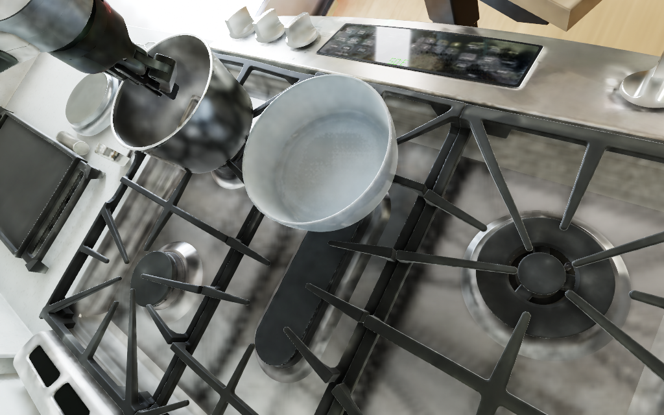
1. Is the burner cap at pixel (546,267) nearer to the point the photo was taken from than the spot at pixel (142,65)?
Yes
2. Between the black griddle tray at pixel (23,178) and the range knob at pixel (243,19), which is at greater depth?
That would be the black griddle tray.
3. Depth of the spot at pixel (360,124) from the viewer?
Somewhere near 0.450m.
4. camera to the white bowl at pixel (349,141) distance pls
About 0.451m from the camera.
